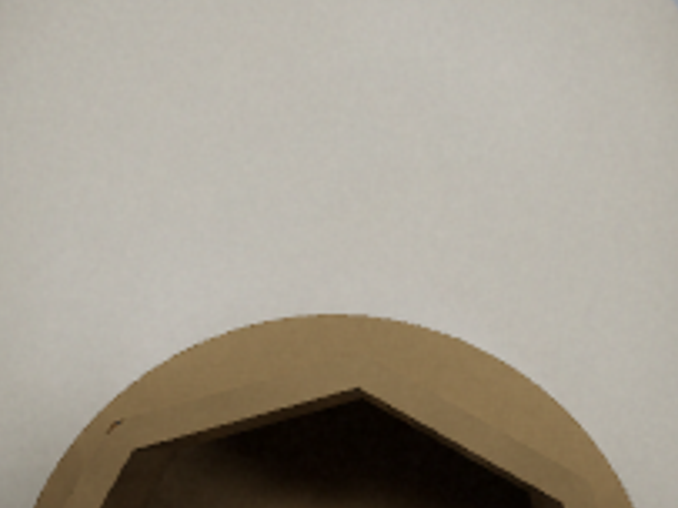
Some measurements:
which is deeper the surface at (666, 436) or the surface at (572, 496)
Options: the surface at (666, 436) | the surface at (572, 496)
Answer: the surface at (666, 436)
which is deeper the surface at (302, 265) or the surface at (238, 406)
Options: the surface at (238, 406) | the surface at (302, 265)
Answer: the surface at (302, 265)
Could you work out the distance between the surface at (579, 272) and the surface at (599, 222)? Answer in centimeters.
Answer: 0.3 cm
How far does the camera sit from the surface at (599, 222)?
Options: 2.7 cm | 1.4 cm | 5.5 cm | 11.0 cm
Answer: 11.0 cm
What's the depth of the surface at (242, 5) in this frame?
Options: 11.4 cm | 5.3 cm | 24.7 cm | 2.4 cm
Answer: 11.4 cm
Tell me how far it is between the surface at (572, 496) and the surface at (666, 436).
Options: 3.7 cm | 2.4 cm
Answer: 2.4 cm
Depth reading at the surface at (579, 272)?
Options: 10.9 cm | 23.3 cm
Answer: 10.9 cm
